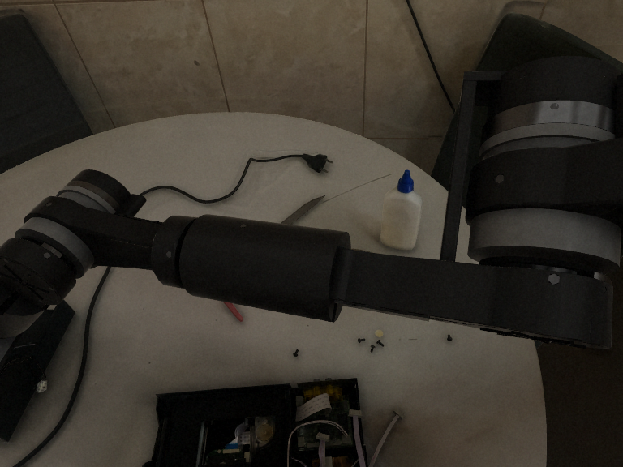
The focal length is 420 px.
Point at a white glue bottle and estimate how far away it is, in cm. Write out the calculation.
Pixel: (407, 211)
Edges: (382, 215), (420, 220)
Size in the image = √((420 − 382)² + (220 − 215)²) = 38 px
Physical size ≈ 5.3 cm
Distance = focal length × physical size ÷ size in the image = 420 × 5.3 ÷ 38 = 58.6 cm
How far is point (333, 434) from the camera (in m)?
0.462
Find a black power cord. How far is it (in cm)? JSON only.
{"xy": [19, 463], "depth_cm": 47.2}
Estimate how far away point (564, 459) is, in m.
1.092
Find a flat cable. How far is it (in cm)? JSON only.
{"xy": [355, 422], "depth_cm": 44.1}
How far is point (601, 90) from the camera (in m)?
0.231
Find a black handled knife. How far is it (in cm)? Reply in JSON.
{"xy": [289, 220], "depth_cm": 69.0}
